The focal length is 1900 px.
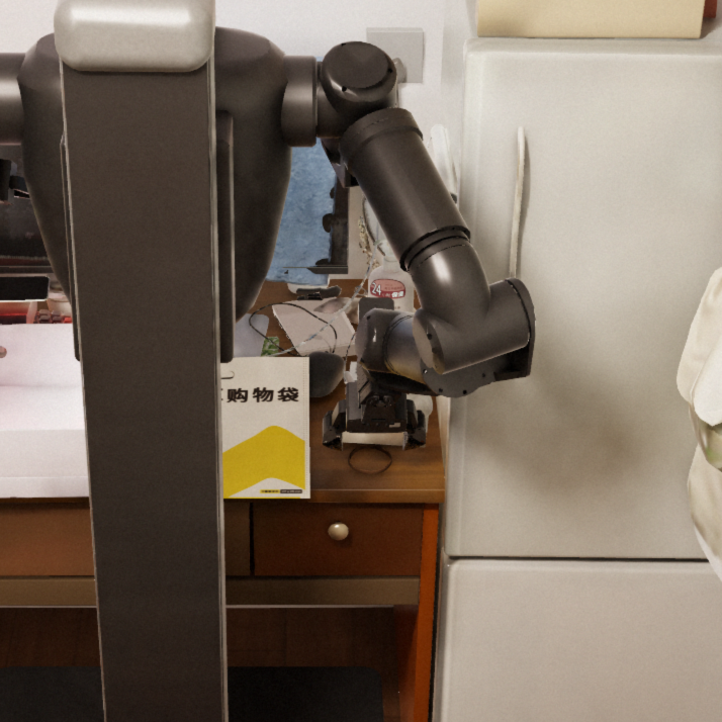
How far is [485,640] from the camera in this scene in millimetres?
2672

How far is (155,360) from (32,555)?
68.5cm

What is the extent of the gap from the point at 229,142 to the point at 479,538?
2.624 feet

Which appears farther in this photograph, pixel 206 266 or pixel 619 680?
pixel 619 680

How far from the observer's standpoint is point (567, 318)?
94.06 inches

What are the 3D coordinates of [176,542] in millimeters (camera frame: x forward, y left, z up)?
(2185, 213, -209)

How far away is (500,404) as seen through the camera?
245.8 cm

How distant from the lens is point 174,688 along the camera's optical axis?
2305 mm

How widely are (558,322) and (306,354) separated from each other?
0.536 metres

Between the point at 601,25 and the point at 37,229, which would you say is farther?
the point at 37,229

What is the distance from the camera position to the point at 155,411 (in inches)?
82.13

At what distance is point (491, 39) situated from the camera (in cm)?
222.7

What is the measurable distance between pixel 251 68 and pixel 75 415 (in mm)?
792

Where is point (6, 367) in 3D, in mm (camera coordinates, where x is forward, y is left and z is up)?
(2740, 513, -10)

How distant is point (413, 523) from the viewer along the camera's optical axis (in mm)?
2622

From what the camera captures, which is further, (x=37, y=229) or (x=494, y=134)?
(x=37, y=229)

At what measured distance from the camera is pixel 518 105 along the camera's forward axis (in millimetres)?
2231
